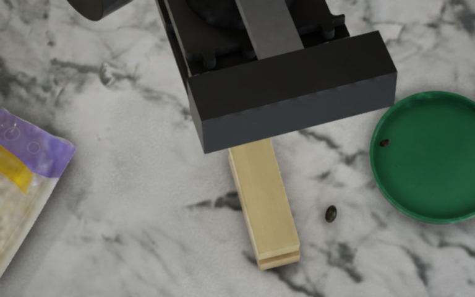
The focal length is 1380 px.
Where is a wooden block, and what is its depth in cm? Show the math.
Location: (261, 190)
Edge pixels: (243, 204), (285, 193)
Size in pixels = √((285 - 243)² + (204 - 193)²) = 43 px
Physical size ≈ 2.6 cm
Distance from the camera = focal length · physical size / size in pixels = 1380 · 2.6 / 43 = 83.4 cm
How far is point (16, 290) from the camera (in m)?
0.833
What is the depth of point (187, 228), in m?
0.847
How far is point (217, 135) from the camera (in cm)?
61.1
